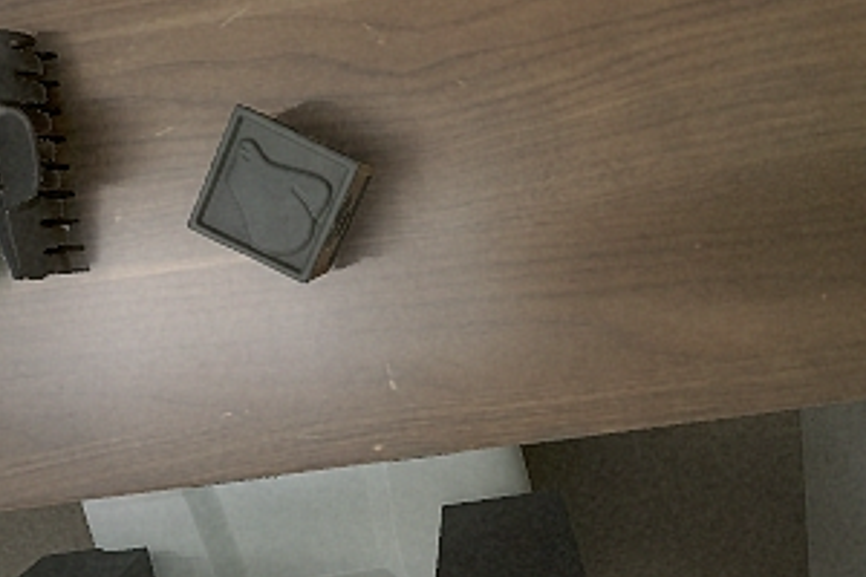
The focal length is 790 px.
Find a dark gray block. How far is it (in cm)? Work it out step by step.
Pixel: (321, 188)
Edges: (210, 163), (348, 229)
Size in pixels = √((348 - 210)² + (229 - 163)²) = 153 px
Physical size ≈ 6.5 cm
Distance from the camera = focal length · physical size / size in pixels = 790 · 6.5 / 153 = 33.6 cm
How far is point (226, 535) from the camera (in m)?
0.969
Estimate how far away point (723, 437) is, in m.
1.273
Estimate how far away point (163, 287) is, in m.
0.377
